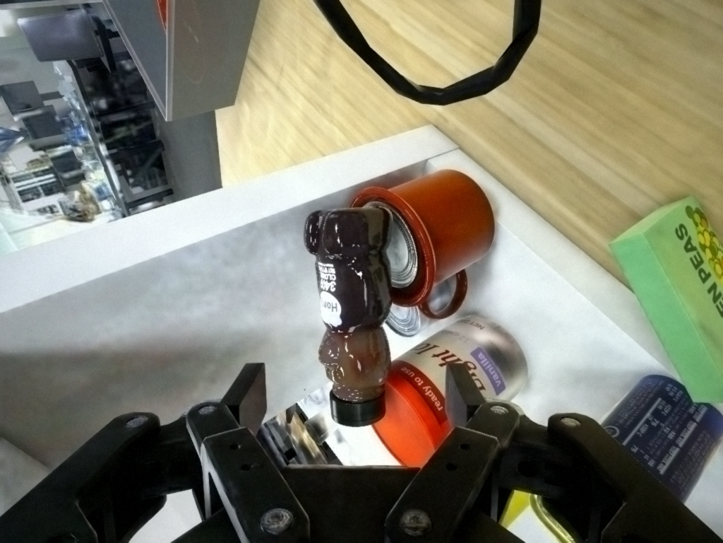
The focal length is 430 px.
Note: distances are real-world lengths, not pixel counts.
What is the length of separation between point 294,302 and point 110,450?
278 mm

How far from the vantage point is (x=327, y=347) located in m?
0.285

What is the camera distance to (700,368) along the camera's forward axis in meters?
0.217

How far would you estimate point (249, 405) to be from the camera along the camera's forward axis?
0.485ft

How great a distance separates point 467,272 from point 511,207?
0.217ft

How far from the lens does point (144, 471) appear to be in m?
0.120

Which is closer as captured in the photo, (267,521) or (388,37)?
(267,521)

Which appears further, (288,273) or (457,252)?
(288,273)

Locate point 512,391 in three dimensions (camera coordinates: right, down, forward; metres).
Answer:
(0.121, 0.096, 0.342)

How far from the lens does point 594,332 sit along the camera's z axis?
0.952ft

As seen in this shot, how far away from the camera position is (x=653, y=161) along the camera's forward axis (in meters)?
0.258

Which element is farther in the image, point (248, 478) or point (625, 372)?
point (625, 372)

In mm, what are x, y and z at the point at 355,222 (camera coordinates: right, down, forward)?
(-4, -30, 263)

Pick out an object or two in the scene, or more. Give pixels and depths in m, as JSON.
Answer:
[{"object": "dark brown bottle", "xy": [362, 258], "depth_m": 0.269}, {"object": "red container", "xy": [445, 197], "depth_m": 0.299}]

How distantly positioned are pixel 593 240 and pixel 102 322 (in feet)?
1.079

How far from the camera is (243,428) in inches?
4.27

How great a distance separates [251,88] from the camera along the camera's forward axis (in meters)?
0.638

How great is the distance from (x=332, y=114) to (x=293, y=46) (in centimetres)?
9.7
